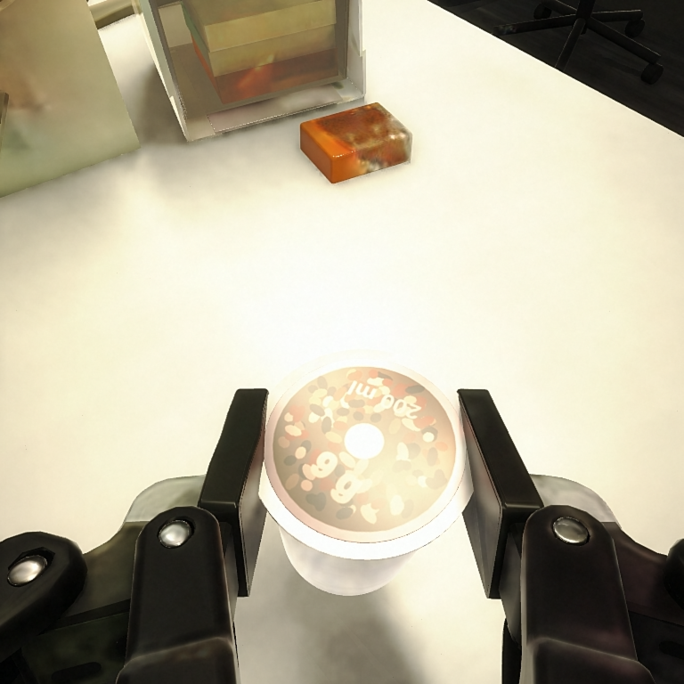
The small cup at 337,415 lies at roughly 11.3 centimetres from the camera.
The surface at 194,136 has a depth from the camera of 32.4 centimetres.
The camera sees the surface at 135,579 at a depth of 7.0 centimetres.
